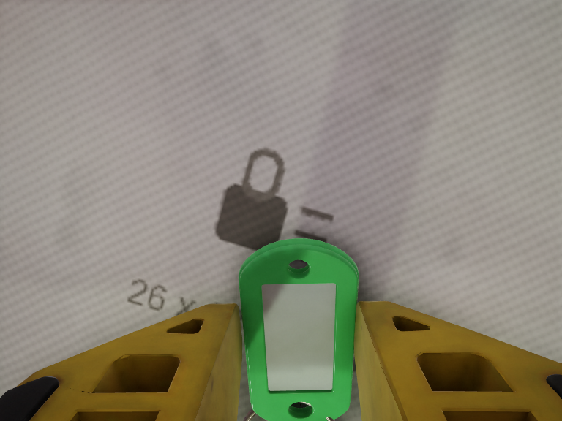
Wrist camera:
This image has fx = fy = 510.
Based on this photo, what's the distance between the spot at pixel column 45, row 384 and the key @ column 282, row 357?
A: 2.8 cm B: 4.7 cm
Answer: B
Let me know the depth of the key @ column 282, row 357.
A: 19.8 cm B: 10.2 cm
Answer: B
Under 20 cm from the camera, the spot at pixel column 263, row 180?
A: Yes B: No
Answer: A
Give me the range from the camera to the spot at pixel column 45, row 384.
A: 6.6 cm B: 11.4 cm C: 33.7 cm D: 19.6 cm
Answer: A
What's the depth to the spot at pixel column 209, row 191?
A: 11.2 cm B: 6.4 cm C: 34.1 cm D: 19.5 cm
Answer: A
Can you tell how far the spot at pixel column 275, row 11 is from the camera?
A: 23.0 cm B: 10.7 cm
Answer: B
The spot at pixel column 46, row 163 is less than 18 cm from camera, true?
A: Yes B: No
Answer: A
How far away from the viewer does the spot at pixel column 119, row 319 sit?
A: 11.6 cm B: 20.3 cm
Answer: A
